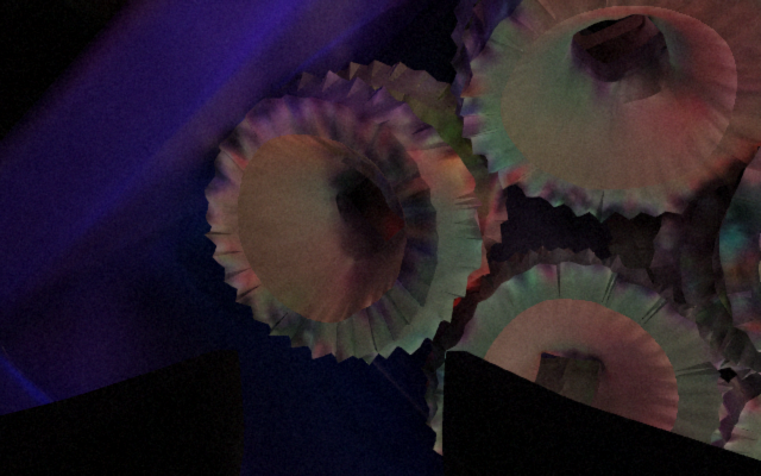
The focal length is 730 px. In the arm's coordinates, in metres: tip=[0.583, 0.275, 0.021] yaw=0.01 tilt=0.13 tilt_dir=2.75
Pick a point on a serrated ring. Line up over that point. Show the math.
Serrated ring: pixel (265, 243)
Where the gripper would land: (412, 195)
Gap right in the picture ≈ -0.032 m
Gap up in the picture ≈ -0.005 m
Picture right, in the arm's axes = (cos(yaw), sin(yaw)) = (cos(0.01), sin(0.01)) = (1.000, 0.010)
Picture up, in the arm's axes = (-sin(yaw), cos(yaw)) = (-0.010, 1.000)
Move = gap right * picture right + gap up * picture up = -0.032 * (1.000, 0.010) + (-0.005) * (-0.010, 1.000) = (-0.032, -0.005) m
New position = tip + move = (0.583, 0.275) + (-0.032, -0.005) = (0.551, 0.270) m
Length of the move = sqrt((-0.032)^2 + (-0.005)^2) = 0.032 m
Lined up before the move (within 0.02 m)? 0.032 >= 0.02, so no
